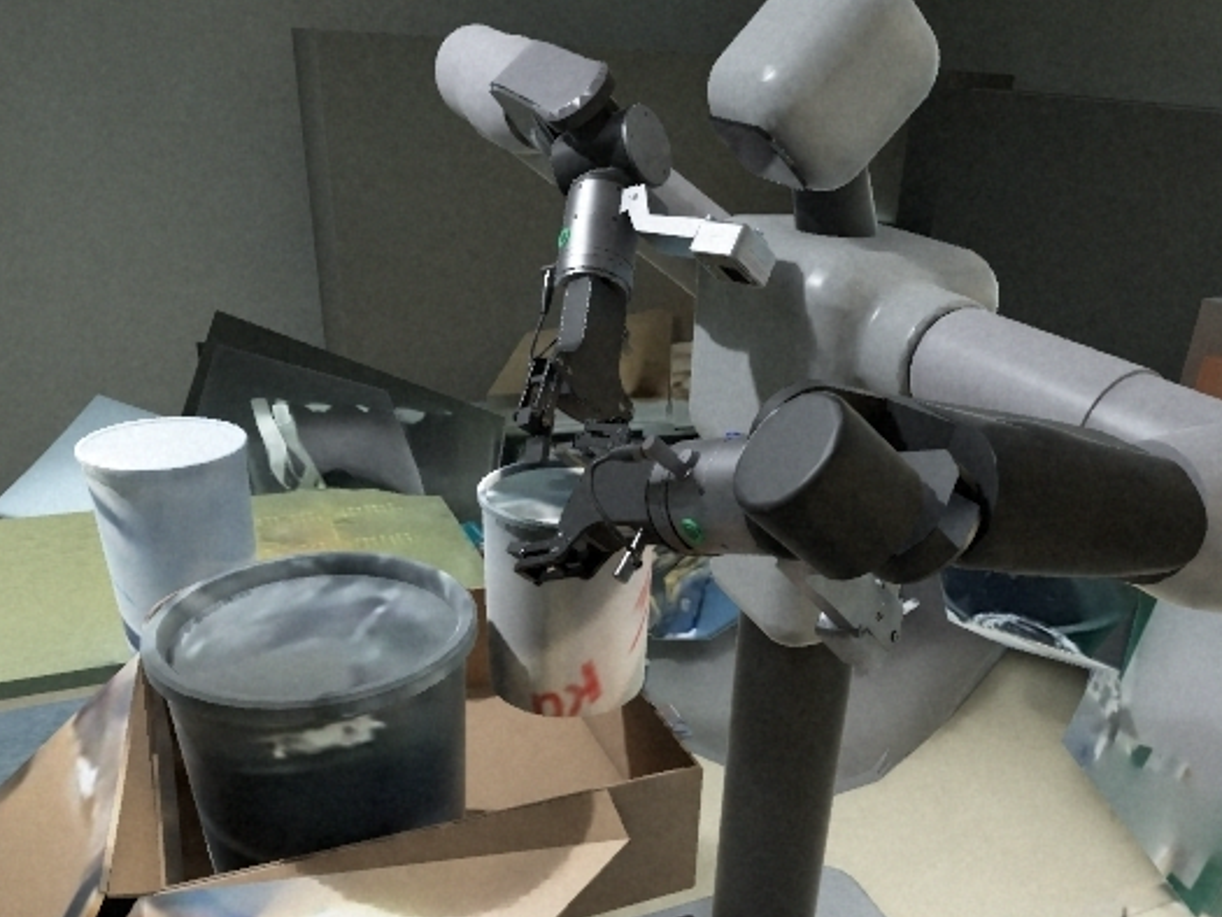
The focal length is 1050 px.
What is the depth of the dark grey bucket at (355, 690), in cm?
59.2
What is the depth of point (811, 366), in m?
0.86
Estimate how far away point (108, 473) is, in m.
0.87
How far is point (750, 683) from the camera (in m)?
1.11
